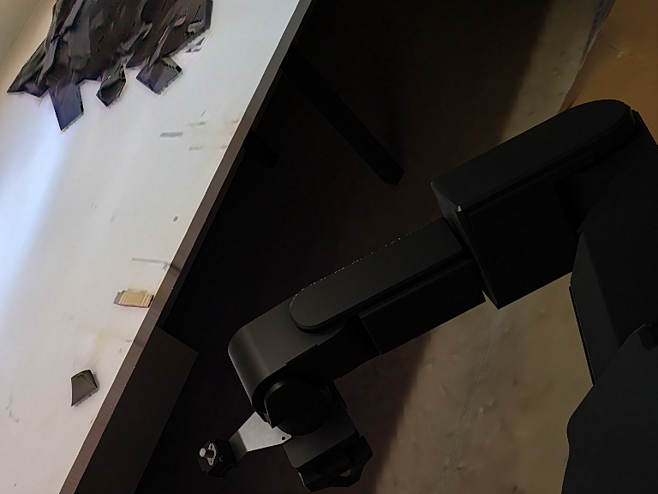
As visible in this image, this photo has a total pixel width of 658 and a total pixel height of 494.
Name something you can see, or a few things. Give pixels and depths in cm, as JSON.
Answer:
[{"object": "black sleeve", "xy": [79, 381], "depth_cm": 118.6}, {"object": "beige strip", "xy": [142, 298], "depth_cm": 122.3}]

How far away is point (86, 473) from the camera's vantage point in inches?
78.15

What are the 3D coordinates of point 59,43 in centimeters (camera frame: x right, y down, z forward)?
(-53.4, -40.3, 171.5)

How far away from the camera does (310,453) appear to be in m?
0.761

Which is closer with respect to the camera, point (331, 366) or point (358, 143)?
point (331, 366)

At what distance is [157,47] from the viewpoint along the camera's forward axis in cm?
156.3

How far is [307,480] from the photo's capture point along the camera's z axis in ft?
2.512

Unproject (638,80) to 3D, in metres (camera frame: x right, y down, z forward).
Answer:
(0.526, -0.283, 1.471)

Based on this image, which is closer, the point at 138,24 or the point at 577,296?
the point at 577,296

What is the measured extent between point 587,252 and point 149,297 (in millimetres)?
772

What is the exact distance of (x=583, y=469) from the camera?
43.7cm

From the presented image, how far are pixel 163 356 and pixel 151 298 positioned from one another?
0.954m

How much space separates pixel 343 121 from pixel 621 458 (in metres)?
1.598

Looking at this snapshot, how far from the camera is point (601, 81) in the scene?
59.63 inches

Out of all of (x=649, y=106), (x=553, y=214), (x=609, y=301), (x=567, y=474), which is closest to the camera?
(x=567, y=474)

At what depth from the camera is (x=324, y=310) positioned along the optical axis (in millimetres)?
695

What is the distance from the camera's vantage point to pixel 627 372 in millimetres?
432

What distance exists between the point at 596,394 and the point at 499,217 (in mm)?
240
